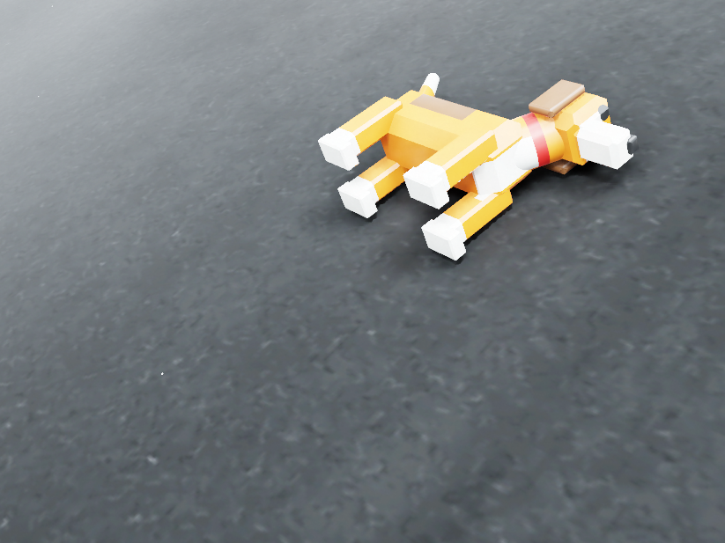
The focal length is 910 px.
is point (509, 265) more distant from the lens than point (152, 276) no
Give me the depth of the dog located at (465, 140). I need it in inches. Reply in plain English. That's 5.6 inches.
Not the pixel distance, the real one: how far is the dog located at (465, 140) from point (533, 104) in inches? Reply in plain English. Just about 0.5 inches.
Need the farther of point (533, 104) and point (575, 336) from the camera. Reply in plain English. point (533, 104)
